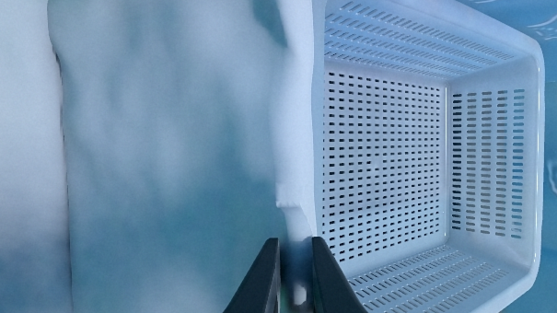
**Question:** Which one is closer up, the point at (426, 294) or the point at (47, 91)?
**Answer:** point at (47, 91)

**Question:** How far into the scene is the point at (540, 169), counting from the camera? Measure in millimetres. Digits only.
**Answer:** 382

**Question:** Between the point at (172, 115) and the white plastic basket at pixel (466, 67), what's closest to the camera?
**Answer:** point at (172, 115)

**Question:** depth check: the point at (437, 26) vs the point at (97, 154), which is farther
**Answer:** point at (437, 26)

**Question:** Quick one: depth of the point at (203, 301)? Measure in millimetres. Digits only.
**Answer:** 148

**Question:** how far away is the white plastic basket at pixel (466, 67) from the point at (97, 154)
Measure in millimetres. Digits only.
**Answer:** 366

